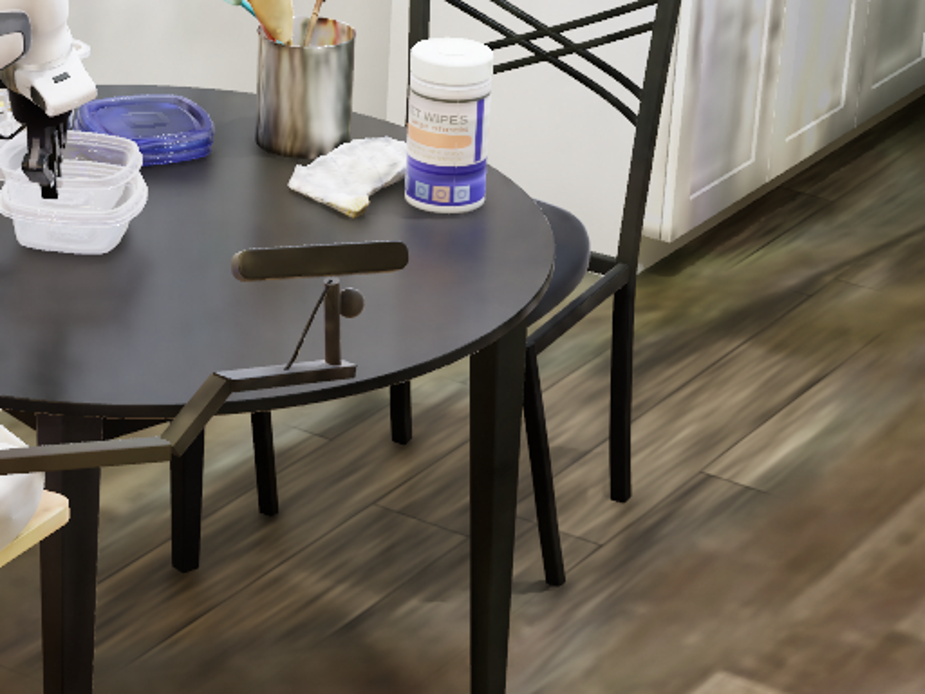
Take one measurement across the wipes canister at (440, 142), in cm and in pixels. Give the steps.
True size: about 10.5 cm
Edges: (406, 141), (487, 145)
Size in the image = sqrt((487 - 406)^2 + (145 - 141)^2) = 81 px
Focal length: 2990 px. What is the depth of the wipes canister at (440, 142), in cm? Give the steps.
Distance from the camera = focal length * true size / size in the image = 2990 * 10.5 / 81 = 387.6 cm
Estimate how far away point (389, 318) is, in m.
3.58
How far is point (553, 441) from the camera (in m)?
5.02
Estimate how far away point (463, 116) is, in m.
3.84
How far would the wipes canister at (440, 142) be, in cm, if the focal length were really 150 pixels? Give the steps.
Distance from the camera = focal length * true size / size in the image = 150 * 10.5 / 81 = 19.4 cm
